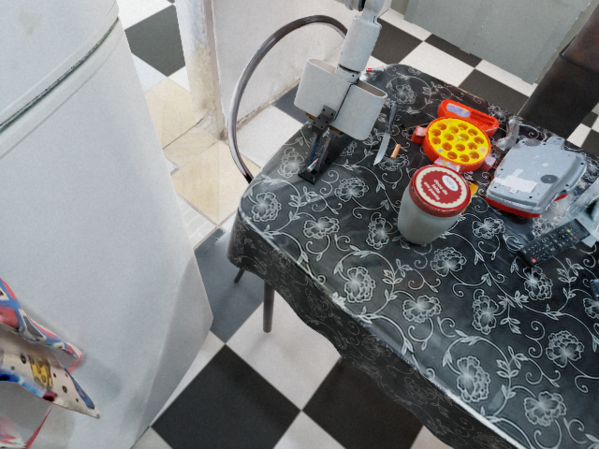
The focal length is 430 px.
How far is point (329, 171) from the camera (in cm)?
91.1
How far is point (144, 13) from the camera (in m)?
2.365
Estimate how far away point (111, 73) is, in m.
0.527
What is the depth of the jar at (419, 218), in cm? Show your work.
Physical span ≈ 8.9 cm
Endpoints: (399, 207), (444, 231)
Apparent span = √((444 - 399)² + (231 - 207)²) = 51 px
Distance = focal length · physical span / apparent span = 430 · 8.9 / 51 = 75.0 cm
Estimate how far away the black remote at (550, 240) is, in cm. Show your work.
Physical span ≈ 4.4 cm
Endpoints: (547, 233), (558, 253)
Apparent span = √((558 - 547)² + (253 - 233)²) = 23 px
Distance = focal length · physical span / apparent span = 430 · 4.4 / 23 = 82.3 cm
